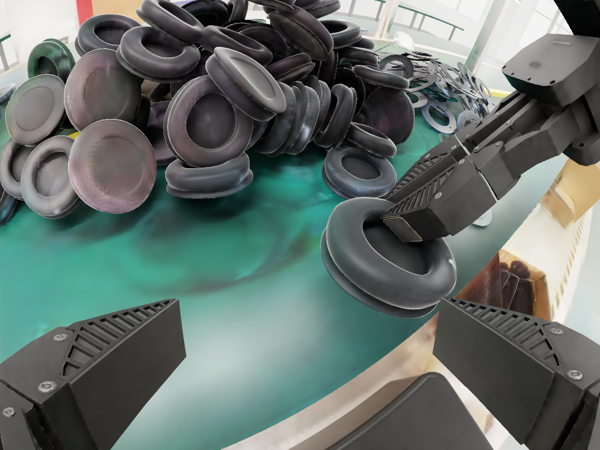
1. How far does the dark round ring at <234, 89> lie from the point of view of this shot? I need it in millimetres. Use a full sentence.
The distance between the camera and the dark round ring at <234, 89> comes out to 212 mm.
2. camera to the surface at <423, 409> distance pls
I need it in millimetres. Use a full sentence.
The range from the camera to the surface at <423, 409> is 544 mm.
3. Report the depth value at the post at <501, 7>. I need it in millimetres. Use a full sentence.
The range from the camera to the post at <501, 7> is 487 mm.
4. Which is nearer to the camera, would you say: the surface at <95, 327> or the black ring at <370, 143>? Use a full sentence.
Measured from the camera, the closer of the surface at <95, 327> and the black ring at <370, 143> is the surface at <95, 327>.
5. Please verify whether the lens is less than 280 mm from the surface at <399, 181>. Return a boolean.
true
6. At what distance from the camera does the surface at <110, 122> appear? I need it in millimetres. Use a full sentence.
From the lens, the surface at <110, 122> is about 208 mm away.
